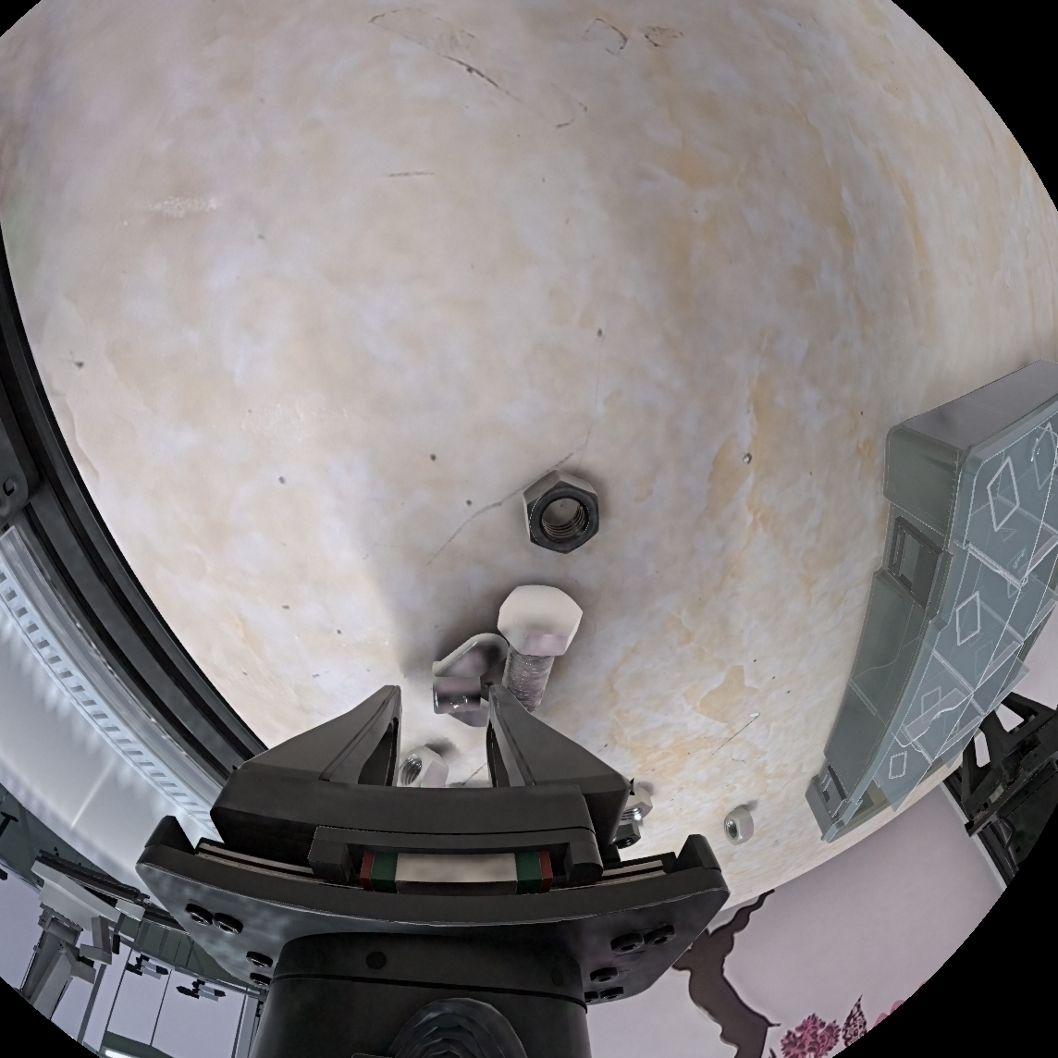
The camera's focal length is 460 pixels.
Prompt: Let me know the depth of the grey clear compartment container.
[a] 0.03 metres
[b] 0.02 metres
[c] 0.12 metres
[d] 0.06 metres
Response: [c] 0.12 metres

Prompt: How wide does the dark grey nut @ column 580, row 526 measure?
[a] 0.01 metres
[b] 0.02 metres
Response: [b] 0.02 metres

